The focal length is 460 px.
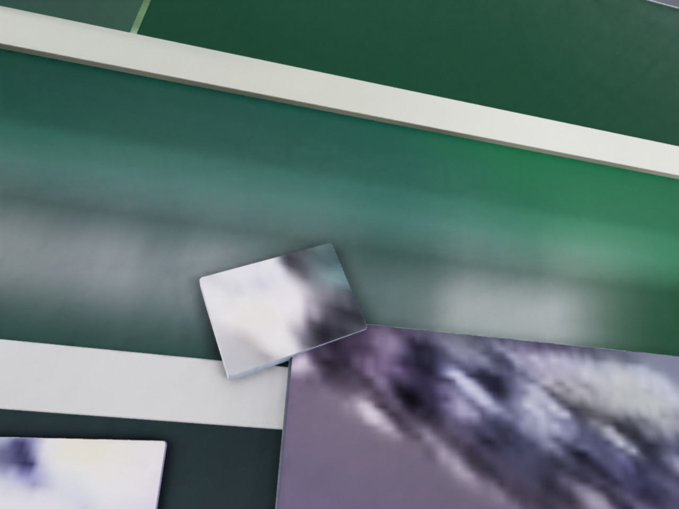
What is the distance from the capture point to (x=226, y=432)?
347 mm

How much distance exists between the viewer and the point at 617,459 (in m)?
0.387

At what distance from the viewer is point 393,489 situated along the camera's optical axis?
34.2 centimetres

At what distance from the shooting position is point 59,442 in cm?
31.6

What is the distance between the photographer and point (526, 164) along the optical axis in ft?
1.702

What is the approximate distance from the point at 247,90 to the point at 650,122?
0.499 m

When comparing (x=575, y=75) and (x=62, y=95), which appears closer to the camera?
(x=62, y=95)

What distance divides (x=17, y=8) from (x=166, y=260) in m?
0.303

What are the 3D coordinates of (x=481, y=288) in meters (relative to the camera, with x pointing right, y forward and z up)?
(0.138, 0.447, -0.033)

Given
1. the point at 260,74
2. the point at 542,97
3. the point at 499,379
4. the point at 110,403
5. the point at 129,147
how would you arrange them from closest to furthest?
1. the point at 110,403
2. the point at 499,379
3. the point at 129,147
4. the point at 260,74
5. the point at 542,97

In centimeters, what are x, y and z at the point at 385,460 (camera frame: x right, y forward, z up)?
(3.5, 34.8, -15.6)

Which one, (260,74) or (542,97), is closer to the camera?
(260,74)

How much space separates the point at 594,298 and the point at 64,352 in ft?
1.586

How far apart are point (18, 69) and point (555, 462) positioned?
1.939ft

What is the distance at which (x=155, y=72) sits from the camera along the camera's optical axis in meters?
0.453

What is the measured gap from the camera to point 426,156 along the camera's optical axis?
0.493 meters

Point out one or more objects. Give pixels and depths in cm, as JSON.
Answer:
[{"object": "white card", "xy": [251, 297], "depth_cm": 37.2}]

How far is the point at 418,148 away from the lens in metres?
0.495
